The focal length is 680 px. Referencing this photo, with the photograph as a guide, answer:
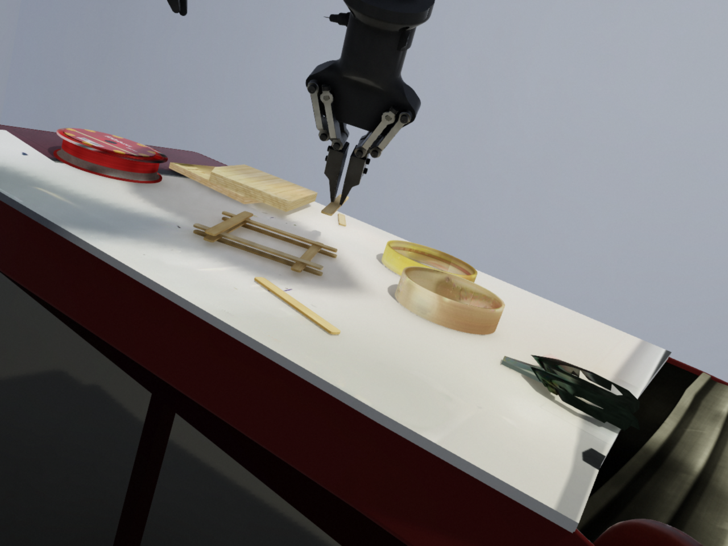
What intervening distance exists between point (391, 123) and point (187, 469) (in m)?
1.11

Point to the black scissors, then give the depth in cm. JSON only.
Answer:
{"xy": [616, 413], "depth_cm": 44.0}

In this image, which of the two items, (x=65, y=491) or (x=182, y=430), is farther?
(x=182, y=430)

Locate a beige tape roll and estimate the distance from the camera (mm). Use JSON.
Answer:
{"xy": [455, 312], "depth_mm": 528}

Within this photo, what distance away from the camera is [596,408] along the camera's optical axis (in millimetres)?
437

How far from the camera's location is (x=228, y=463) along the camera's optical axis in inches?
58.74

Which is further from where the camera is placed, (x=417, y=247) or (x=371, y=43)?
(x=417, y=247)

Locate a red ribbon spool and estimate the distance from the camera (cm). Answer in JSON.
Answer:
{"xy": [76, 144], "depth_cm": 63.8}

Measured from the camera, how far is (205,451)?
1.51 metres

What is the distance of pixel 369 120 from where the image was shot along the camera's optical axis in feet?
1.81

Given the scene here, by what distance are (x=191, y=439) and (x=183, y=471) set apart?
0.13m

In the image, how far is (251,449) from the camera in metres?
0.44

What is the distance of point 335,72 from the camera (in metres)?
0.53

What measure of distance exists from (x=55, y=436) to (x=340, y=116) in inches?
44.85

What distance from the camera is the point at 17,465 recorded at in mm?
1275

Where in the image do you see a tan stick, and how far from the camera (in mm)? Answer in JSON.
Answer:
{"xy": [266, 283], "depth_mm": 489}

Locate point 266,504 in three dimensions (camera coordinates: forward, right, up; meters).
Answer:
(1.396, -0.202, -0.479)

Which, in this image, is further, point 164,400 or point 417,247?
point 417,247

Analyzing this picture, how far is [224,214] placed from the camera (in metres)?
0.63

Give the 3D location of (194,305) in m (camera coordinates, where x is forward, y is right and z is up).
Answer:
(0.417, -0.105, -0.020)

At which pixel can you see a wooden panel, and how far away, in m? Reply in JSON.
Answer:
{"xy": [249, 187], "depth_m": 0.727}

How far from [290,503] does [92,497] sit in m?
0.99
